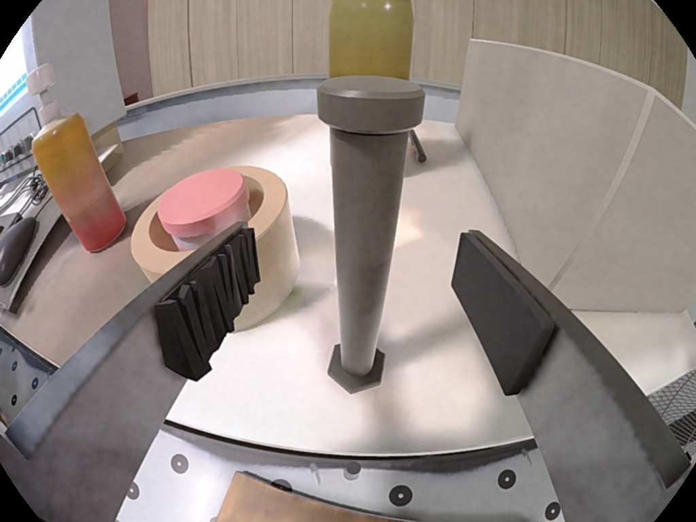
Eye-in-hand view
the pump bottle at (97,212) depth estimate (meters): 0.192
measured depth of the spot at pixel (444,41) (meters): 1.011
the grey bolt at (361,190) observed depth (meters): 0.057
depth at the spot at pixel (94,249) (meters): 0.207
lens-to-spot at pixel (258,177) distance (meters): 0.173
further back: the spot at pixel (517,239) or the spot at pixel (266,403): spot at pixel (517,239)
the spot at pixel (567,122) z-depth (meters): 0.131
